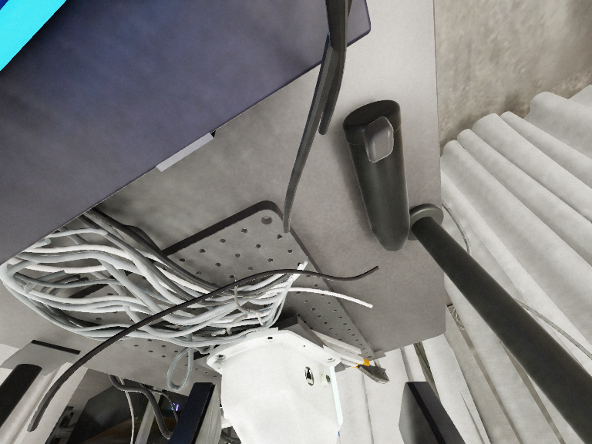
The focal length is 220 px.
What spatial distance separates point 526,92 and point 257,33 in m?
1.442

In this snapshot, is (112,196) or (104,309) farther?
(104,309)

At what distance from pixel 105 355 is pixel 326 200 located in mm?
442

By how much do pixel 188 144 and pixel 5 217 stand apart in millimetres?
91

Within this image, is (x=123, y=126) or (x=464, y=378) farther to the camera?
(x=464, y=378)

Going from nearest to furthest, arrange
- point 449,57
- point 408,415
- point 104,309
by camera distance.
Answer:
1. point 408,415
2. point 104,309
3. point 449,57

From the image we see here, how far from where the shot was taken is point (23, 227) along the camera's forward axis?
101mm

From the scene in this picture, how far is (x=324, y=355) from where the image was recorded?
1.123ft

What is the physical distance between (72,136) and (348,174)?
0.186 metres

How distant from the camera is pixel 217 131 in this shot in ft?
0.564

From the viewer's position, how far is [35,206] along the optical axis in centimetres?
9.6

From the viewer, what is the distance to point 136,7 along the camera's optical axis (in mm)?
63

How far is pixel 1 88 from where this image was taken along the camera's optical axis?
0.071m

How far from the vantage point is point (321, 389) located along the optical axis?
315 millimetres

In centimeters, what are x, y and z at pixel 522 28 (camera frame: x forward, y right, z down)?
(81.6, 84.4, -72.4)

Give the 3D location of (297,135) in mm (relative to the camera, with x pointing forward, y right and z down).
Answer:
(181, 2, -72)

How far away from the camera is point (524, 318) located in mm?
153

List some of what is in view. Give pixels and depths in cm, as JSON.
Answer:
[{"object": "black cylinder", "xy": [382, 123], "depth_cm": 13.4}]
